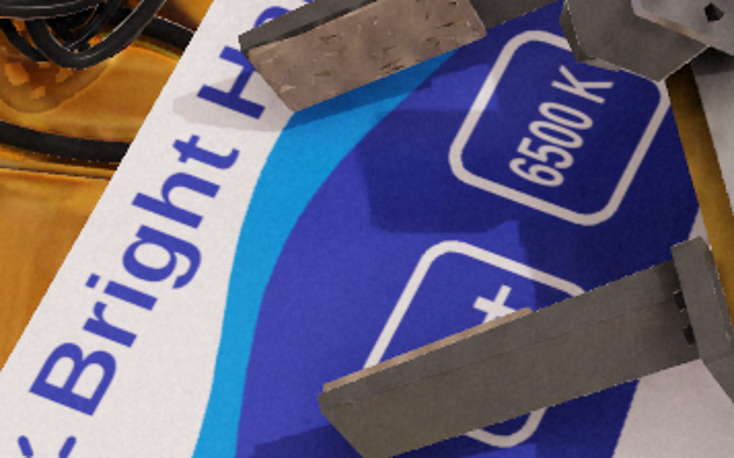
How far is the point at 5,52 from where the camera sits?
49.65 inches

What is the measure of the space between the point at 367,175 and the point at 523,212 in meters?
0.034

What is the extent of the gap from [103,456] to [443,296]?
0.079 meters

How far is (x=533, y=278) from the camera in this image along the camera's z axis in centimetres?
100.9

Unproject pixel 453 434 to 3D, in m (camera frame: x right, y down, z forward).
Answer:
(0.017, 0.041, 0.970)

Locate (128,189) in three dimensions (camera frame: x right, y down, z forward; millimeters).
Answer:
(-50, -8, 1023)

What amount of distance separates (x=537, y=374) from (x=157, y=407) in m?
0.087

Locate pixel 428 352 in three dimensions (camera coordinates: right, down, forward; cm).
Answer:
(1.2, 2.4, 95.1)

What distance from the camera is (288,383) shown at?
99.7 cm

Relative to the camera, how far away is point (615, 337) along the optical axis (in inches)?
37.22

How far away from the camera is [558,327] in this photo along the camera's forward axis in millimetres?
942

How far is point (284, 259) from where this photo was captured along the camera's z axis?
3.324 ft

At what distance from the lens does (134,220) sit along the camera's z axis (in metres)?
1.019

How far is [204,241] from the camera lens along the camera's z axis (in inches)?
40.00

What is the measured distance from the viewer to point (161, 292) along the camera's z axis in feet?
3.312
